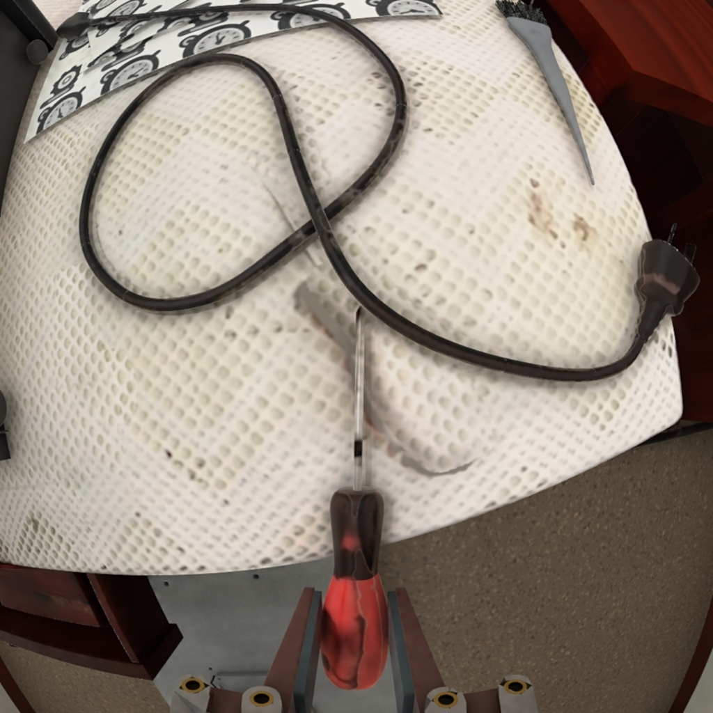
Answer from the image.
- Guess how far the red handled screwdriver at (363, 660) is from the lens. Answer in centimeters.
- Around 10.3 cm.
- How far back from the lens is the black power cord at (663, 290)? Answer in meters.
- Somewhere near 0.122 m.
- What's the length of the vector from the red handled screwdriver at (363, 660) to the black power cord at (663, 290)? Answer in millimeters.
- 200 mm or so.
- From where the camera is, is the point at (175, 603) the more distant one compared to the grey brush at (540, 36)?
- yes
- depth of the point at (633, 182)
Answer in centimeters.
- About 70.2 cm.
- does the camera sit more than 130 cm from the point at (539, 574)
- no
